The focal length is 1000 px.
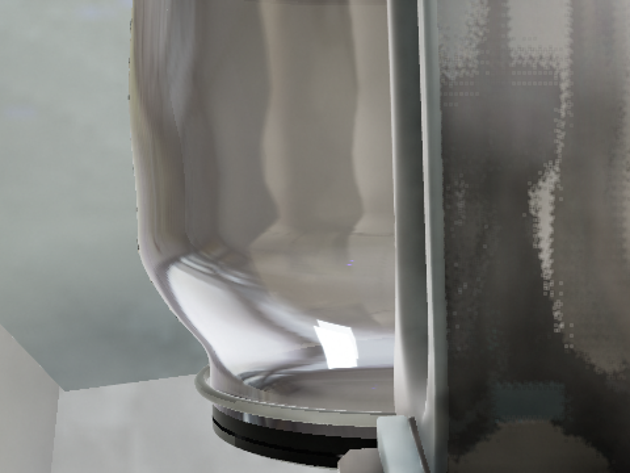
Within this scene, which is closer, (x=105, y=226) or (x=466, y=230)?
(x=466, y=230)

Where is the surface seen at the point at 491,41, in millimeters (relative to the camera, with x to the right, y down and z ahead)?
(22, -24, 125)

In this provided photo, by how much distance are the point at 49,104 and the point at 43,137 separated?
0.021 m

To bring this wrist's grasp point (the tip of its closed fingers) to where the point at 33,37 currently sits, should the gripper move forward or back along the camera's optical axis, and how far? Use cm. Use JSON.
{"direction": "forward", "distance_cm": 21.2}

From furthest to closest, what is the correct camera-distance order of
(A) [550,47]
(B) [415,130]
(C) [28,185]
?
1. (C) [28,185]
2. (B) [415,130]
3. (A) [550,47]

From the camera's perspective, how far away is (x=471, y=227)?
0.420ft

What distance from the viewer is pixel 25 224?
477 mm

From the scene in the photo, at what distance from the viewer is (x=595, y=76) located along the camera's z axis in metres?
0.126

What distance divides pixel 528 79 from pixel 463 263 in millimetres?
25

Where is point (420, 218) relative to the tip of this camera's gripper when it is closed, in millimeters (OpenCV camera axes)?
(-13, -41, 11)

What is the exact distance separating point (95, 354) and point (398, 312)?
43.1 cm

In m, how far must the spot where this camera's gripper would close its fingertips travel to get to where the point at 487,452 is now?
0.037

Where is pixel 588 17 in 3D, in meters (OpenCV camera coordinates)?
(0.034, -0.027, 0.125)

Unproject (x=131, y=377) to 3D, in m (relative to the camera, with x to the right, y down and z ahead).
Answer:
(-0.112, 0.086, 0.612)

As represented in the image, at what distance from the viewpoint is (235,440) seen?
0.228 meters

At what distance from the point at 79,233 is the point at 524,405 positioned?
0.383m

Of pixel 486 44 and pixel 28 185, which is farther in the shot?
pixel 28 185

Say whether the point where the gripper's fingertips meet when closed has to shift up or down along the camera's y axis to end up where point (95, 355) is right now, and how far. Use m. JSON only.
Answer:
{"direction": "down", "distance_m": 0.032}

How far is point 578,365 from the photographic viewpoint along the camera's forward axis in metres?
0.129

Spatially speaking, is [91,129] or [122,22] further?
[91,129]

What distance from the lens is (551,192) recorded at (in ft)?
0.414

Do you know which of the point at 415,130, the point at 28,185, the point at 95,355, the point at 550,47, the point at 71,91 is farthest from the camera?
the point at 95,355

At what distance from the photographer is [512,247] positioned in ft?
0.418

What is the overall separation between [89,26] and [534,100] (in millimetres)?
281

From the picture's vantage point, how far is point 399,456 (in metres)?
0.146

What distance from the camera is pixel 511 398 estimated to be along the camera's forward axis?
0.129m

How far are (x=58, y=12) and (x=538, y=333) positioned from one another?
0.286 metres
